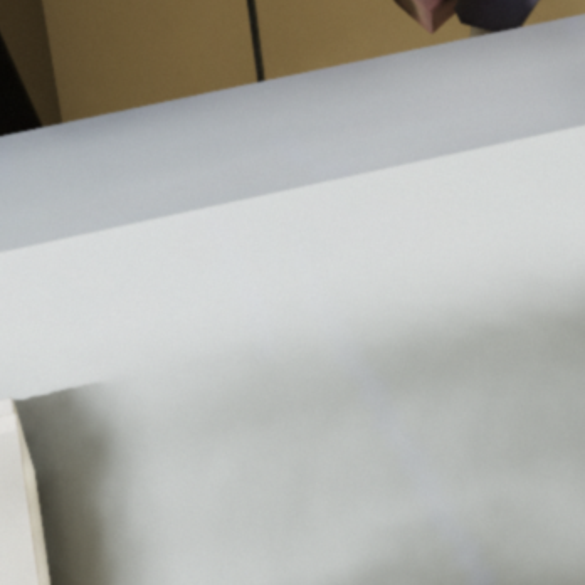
What's the depth of the spot at pixel (x=63, y=197) in this frame in centimetres? Answer: Its depth is about 26.2 cm.
Length of the straight line joining the spot at pixel (x=261, y=523) and the spot at pixel (x=505, y=552) in centimetres? Answer: Estimated: 4.6 cm.
If I'm looking through this camera, how far away is the spot at pixel (x=115, y=414) in centimetres? Answer: About 24.0 cm from the camera.
How far off is the spot at pixel (x=261, y=523) from whoever took this picture in centimetres? Answer: 23.1 cm from the camera.
I'm trying to figure out if the spot at pixel (x=426, y=66) or the spot at pixel (x=505, y=552) is closer to the camera. Which? Answer: The spot at pixel (x=505, y=552), I think.
